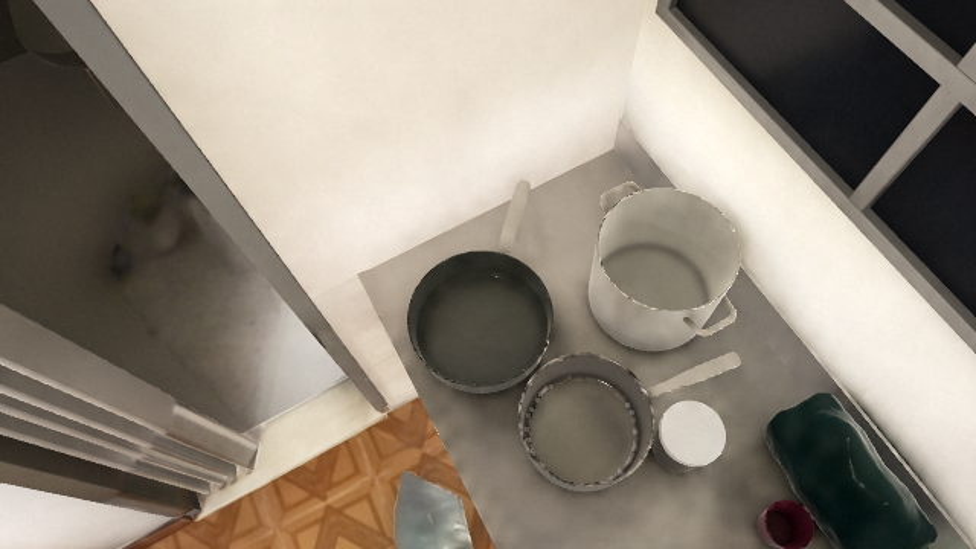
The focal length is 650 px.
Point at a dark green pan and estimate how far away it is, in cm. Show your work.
Location: (476, 345)
Edge pixels: (457, 254), (547, 344)
Apparent size = √((547 - 457)² + (344 - 254)²) = 127 px
Physical size ≈ 22.5 cm
Distance = focal length × physical size / apparent size = 650 × 22.5 / 127 = 115.2 cm
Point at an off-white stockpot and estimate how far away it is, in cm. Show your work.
Location: (664, 235)
Edge pixels: (655, 350), (677, 189)
Apparent size = √((677 - 655)² + (350 - 189)²) = 162 px
Physical size ≈ 27.2 cm
Distance = focal length × physical size / apparent size = 650 × 27.2 / 162 = 109.1 cm
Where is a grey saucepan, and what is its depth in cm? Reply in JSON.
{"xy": [589, 417], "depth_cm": 109.8}
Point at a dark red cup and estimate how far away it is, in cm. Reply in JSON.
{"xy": [796, 534], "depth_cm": 99.1}
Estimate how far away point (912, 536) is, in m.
0.906
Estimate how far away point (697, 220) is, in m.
1.103
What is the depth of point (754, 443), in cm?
106.8
